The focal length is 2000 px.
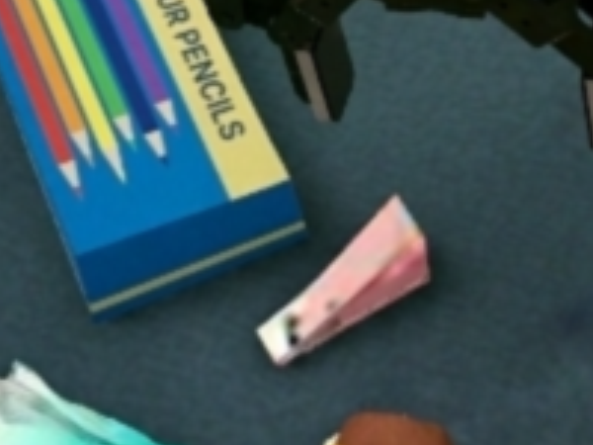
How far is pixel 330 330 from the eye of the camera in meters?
0.88

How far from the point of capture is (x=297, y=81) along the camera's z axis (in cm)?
64.9

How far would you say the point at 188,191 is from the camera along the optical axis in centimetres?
87.4

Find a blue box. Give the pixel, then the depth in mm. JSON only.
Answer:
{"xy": [117, 57], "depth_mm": 919}

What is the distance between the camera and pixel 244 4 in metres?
0.62

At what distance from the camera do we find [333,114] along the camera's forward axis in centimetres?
65.0

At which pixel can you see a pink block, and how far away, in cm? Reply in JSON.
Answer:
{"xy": [383, 274], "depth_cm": 86.7}
